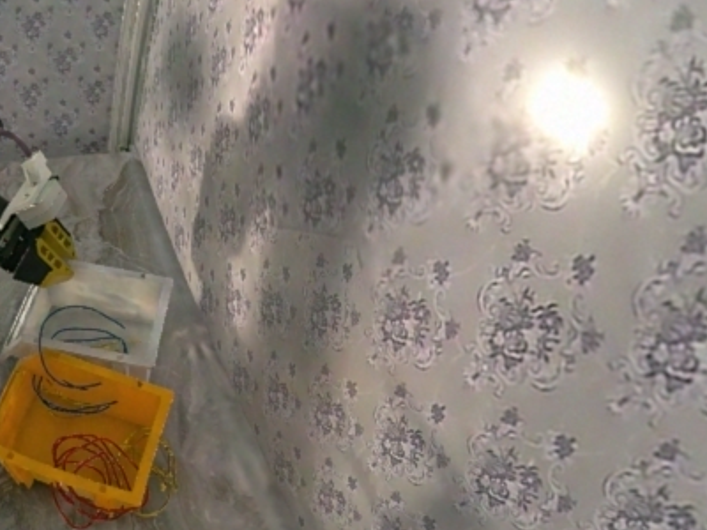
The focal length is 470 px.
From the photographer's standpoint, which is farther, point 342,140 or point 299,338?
point 299,338

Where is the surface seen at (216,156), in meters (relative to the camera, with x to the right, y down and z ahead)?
(-0.147, -0.119, 0.486)

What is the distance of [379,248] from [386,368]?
0.08m

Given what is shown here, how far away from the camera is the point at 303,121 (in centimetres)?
34.8

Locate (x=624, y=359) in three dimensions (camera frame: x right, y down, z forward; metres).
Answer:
(0.118, 0.039, 0.178)

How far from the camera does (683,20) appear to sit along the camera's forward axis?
0.444 ft

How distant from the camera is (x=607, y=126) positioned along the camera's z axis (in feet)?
0.57

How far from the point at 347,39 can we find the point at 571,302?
0.22m

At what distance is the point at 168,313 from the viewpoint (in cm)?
56.5

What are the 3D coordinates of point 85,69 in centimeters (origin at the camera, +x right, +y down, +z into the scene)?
(-44.2, -33.7, 65.4)

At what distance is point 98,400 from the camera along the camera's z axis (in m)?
0.42

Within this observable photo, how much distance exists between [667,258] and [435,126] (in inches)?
5.50

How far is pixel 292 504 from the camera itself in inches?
17.48

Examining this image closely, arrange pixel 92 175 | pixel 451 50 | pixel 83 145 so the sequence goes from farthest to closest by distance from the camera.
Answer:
1. pixel 83 145
2. pixel 92 175
3. pixel 451 50

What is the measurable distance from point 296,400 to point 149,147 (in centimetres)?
52.2

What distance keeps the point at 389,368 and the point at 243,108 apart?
280 mm

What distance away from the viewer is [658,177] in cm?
15.9

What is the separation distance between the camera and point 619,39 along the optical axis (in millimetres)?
159

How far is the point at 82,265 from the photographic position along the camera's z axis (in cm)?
46.2

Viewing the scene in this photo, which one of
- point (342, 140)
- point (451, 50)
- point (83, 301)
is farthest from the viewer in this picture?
point (83, 301)

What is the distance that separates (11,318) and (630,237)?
60.1cm

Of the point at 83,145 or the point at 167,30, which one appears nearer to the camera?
the point at 167,30

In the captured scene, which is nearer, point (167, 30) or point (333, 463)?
point (333, 463)
